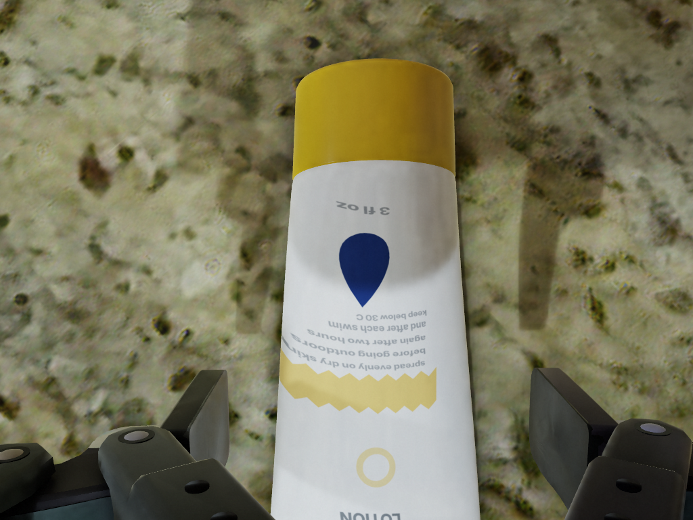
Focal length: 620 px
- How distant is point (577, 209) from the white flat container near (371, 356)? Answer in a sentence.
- distance from the white flat container near (371, 356) to point (577, 209) is roughly 78 millimetres
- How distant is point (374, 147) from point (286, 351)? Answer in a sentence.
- distance from point (286, 351) to point (374, 147) is roughly 55 millimetres
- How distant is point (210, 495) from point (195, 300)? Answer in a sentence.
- distance from point (195, 300) to point (210, 495) is roughly 104 millimetres
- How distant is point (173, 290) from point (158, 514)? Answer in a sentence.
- distance from point (158, 514) to point (173, 290) is roughly 109 millimetres
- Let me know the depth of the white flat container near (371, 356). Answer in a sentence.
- The camera sees the white flat container near (371, 356) at a depth of 150 millimetres.
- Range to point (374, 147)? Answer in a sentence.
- The depth of point (374, 147) is 150 millimetres.
